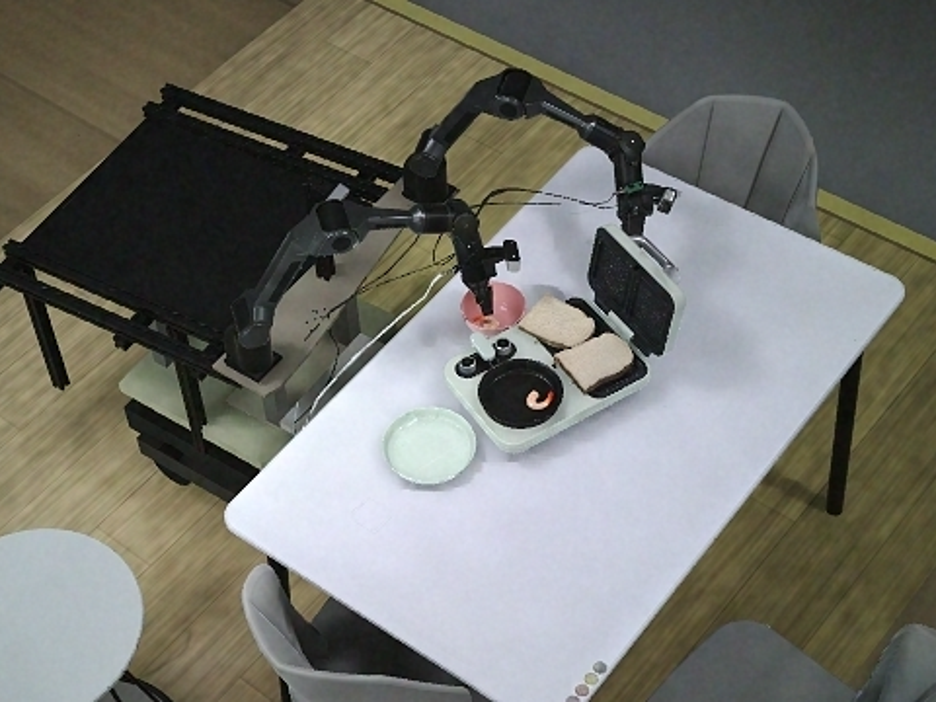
Teleop here, how wide is the light green plate at pixel (447, 437) so I can set the jaws in m? Roughly is fine.
0.2 m

I'd like the distance from the camera to the light green plate at pixel (447, 437).
Options: 3.4 m | 4.8 m
3.4 m

